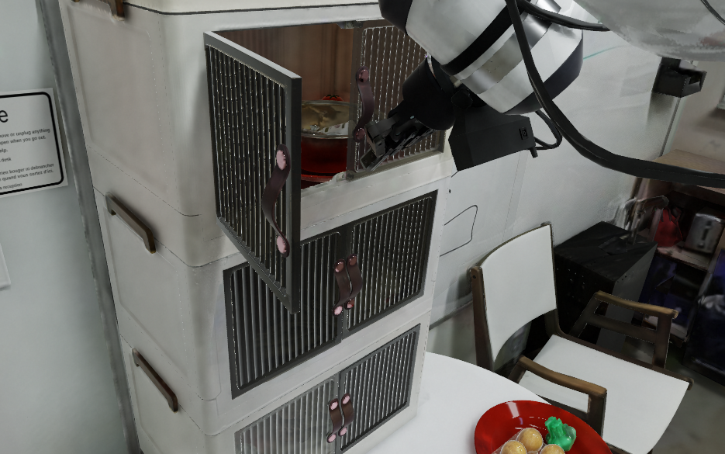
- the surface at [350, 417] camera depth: 93.7 centimetres
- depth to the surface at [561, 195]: 199.3 centimetres
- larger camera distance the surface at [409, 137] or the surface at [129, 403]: the surface at [129, 403]
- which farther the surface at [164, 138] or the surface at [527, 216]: the surface at [527, 216]
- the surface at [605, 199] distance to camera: 230.6 centimetres
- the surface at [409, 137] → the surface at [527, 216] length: 132.4 centimetres
